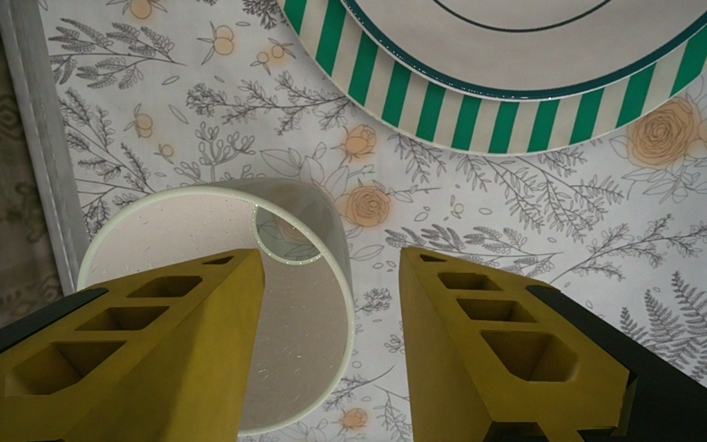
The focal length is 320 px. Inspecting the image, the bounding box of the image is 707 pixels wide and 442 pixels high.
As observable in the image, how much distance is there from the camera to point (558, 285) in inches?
8.24

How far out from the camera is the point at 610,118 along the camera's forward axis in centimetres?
16.0

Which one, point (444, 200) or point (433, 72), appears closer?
point (433, 72)

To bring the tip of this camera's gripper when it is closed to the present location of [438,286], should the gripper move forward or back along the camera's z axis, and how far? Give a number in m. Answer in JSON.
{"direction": "back", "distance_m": 0.033}

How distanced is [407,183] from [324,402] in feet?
0.569

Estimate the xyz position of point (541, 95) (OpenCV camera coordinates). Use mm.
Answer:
(82, -54, 138)

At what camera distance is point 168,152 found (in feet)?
0.637

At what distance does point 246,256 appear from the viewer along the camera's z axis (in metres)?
0.079

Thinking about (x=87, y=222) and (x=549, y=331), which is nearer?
(x=549, y=331)

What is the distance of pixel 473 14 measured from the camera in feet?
0.482

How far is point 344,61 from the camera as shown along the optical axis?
0.158 metres

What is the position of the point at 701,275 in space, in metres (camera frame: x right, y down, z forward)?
(0.225, 0.036, 0.205)

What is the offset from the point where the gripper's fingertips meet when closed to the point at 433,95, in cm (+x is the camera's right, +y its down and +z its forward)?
(4.8, -7.6, 7.0)

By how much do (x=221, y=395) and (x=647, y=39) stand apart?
0.661 feet

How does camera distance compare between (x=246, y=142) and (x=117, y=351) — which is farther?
(x=246, y=142)

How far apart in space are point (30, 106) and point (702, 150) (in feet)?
1.479

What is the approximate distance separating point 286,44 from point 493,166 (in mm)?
139

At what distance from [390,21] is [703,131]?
0.196 m

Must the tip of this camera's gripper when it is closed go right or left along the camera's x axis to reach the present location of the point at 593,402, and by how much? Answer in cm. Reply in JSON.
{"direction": "right", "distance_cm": 3.1}

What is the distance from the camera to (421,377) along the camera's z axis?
63 millimetres

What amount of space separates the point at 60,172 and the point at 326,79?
0.750 feet

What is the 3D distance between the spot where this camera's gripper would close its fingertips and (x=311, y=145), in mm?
115

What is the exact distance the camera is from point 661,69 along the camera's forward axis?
15.6 centimetres

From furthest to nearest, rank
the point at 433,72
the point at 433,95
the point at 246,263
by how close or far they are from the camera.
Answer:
the point at 433,95, the point at 433,72, the point at 246,263

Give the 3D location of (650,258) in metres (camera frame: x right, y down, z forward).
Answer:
(0.190, 0.024, 0.203)

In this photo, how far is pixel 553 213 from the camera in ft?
0.648

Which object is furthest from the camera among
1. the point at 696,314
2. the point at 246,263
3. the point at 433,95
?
the point at 696,314
